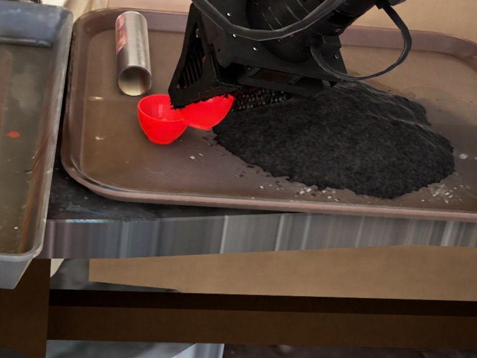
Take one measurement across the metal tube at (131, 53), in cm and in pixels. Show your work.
Physical size ~ 2.8 cm
Opposite edges: (116, 54), (149, 52)
Size in the image = sqrt((149 - 116)**2 + (54 - 52)**2) = 33 px
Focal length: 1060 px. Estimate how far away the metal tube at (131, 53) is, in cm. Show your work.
Distance = focal length * physical size / size in the image = 1060 * 2.8 / 33 = 89.9 cm
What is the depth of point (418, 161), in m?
0.820
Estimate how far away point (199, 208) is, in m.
0.751
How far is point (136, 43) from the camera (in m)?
0.899
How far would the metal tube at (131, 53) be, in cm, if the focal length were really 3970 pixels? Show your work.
Distance = focal length * physical size / size in the image = 3970 * 2.8 / 33 = 336.8 cm
